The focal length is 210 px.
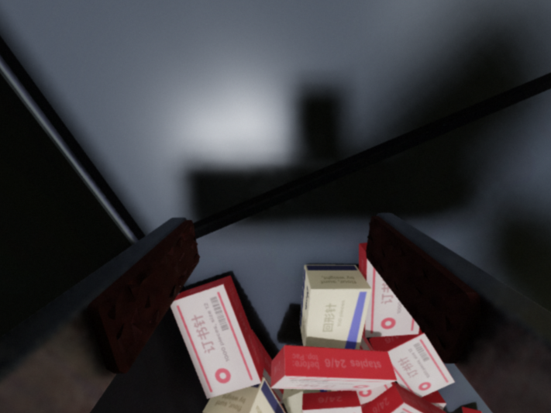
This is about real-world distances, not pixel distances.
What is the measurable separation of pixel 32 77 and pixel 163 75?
63mm

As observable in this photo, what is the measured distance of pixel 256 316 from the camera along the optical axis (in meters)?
0.155

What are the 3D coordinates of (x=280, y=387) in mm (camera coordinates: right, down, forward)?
(4, 115, 128)

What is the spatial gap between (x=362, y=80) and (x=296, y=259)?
4.41 inches

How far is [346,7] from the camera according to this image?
100 mm

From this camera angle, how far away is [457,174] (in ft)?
0.405

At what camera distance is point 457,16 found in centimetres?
10.1

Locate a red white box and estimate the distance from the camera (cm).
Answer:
[311, 371], 11.1 cm

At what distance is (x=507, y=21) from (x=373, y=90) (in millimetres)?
70

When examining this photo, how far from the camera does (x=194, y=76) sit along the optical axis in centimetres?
10.9

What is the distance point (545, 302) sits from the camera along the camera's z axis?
0.153 meters

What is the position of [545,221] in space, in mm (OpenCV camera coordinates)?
(183, 10, 133)

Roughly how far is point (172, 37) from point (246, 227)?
10.3 cm

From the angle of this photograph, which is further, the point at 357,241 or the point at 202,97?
the point at 357,241

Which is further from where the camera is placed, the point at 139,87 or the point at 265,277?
the point at 265,277

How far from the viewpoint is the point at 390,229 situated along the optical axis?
0.194ft

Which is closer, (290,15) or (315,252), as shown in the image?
(290,15)

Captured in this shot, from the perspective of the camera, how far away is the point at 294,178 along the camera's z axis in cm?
12.4
